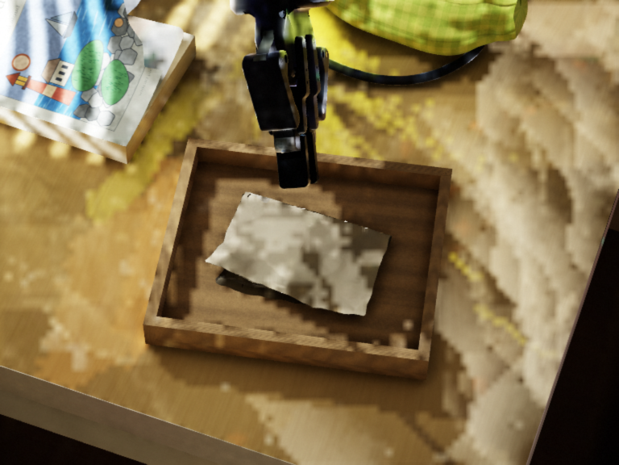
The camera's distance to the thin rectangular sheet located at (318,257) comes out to 4 feet.
